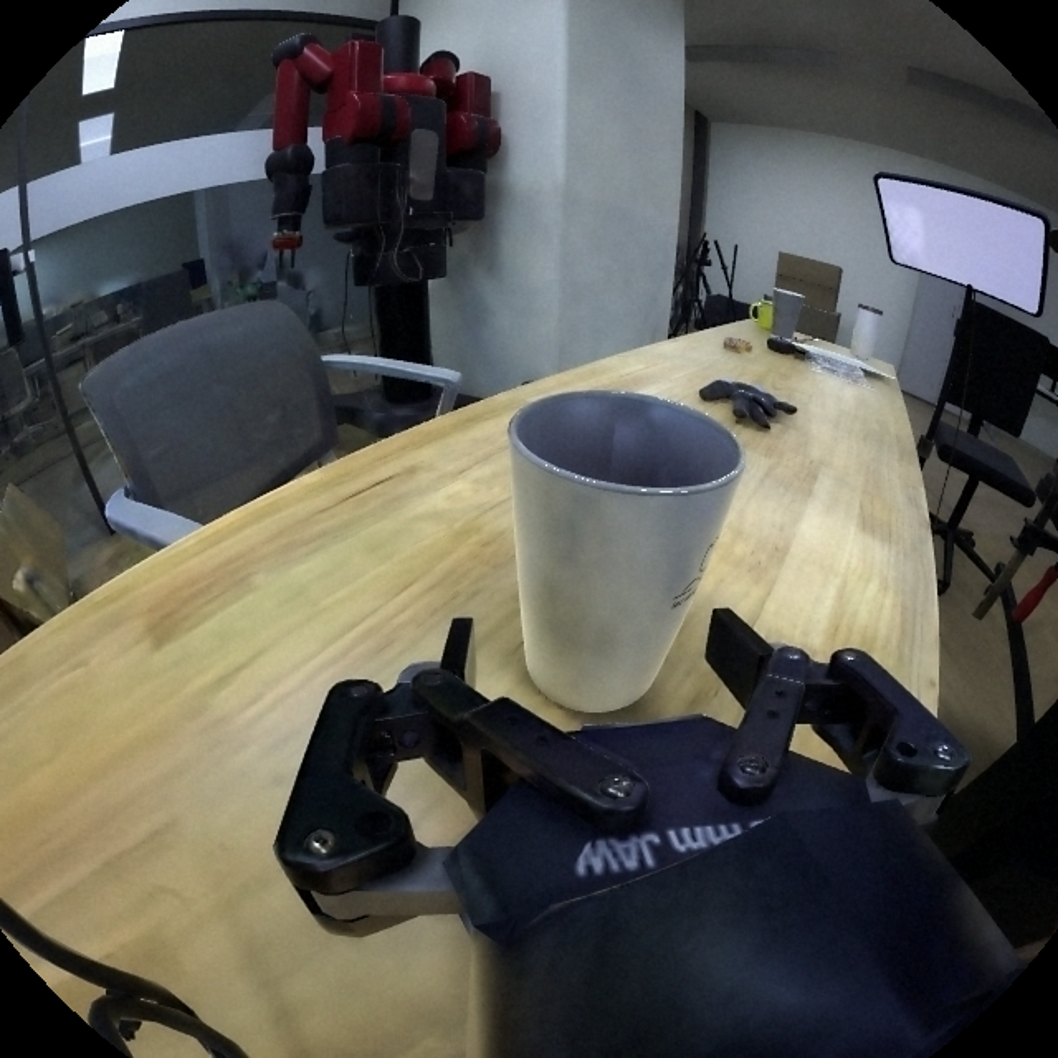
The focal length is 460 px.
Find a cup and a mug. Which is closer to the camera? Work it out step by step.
Cup: pixel (787, 308), depth ≈ 96.5 cm
Mug: pixel (597, 543), depth ≈ 13.6 cm
Comparison: 13.6 < 96.5
Answer: mug
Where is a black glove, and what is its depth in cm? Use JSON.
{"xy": [741, 392], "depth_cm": 53.9}
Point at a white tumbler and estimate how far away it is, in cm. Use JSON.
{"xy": [863, 336], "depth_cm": 99.3}
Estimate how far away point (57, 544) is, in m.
0.849
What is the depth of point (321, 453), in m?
0.844
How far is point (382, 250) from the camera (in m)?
1.203
